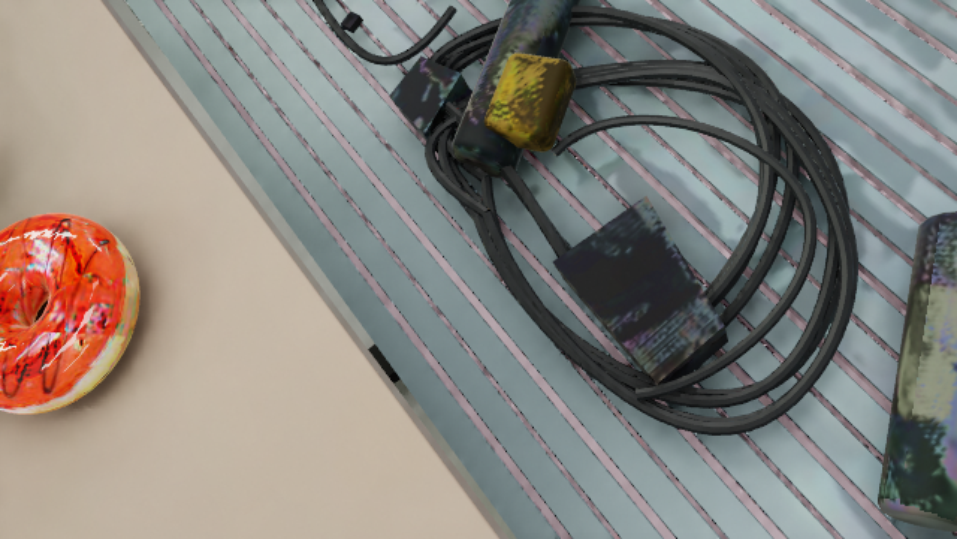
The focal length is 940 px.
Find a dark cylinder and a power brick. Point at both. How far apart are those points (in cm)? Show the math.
Dark cylinder: pixel (519, 71), depth ≈ 52.9 cm
Power brick: pixel (609, 279), depth ≈ 48.4 cm
Offset in the image plane ≈ 12.4 cm
Depth offset = 52.9 - 48.4 = 4.5 cm
Total distance = sqrt(offset in the image plane^2 + depth offset^2) = sqrt(12.4^2 + 4.5^2) = 13.2 cm
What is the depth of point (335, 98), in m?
0.624
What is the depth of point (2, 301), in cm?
42.3
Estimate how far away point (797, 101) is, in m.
0.521
